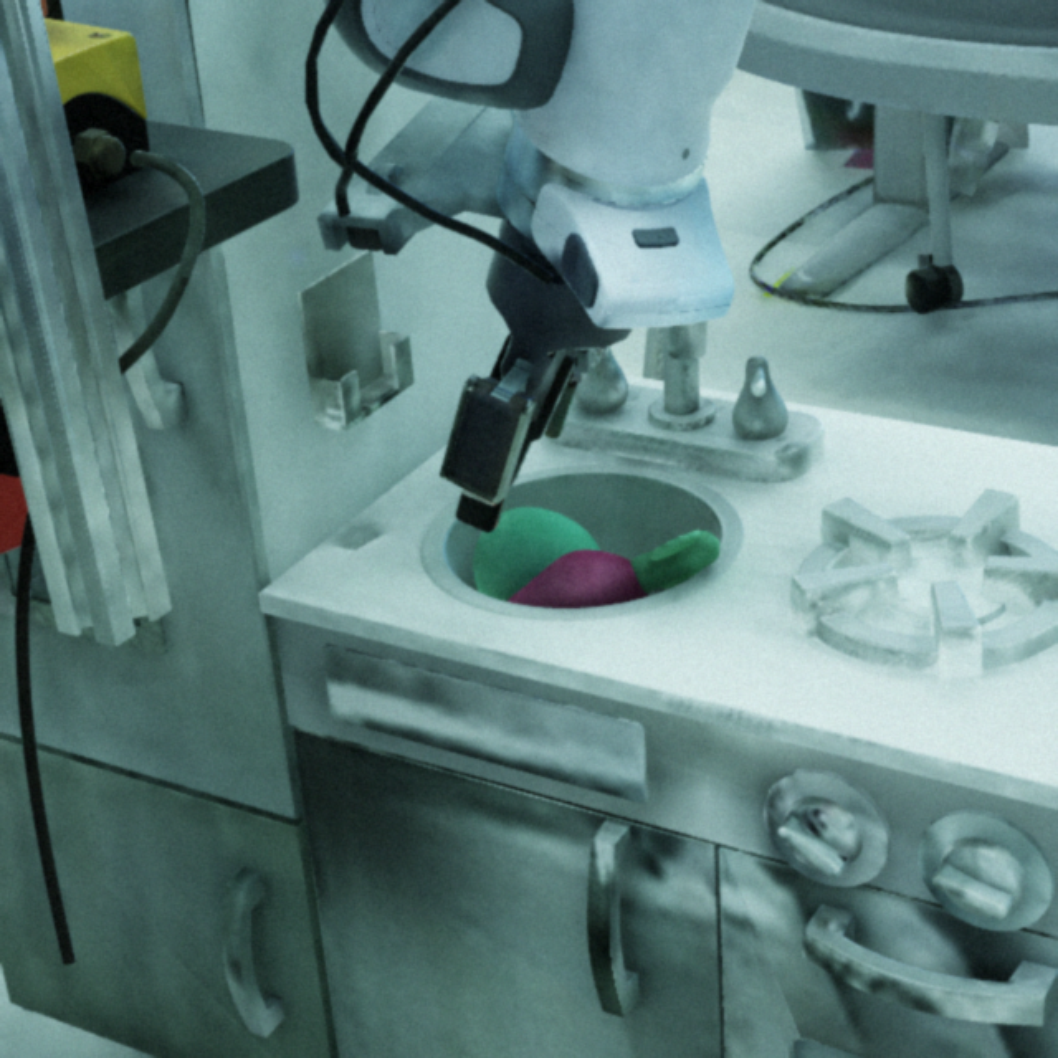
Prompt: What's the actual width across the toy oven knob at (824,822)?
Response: 37 millimetres

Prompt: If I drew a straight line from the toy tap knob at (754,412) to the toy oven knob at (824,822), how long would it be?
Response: 270 millimetres

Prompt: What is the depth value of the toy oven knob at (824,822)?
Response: 947 millimetres

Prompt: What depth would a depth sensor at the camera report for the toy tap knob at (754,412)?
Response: 1137 millimetres

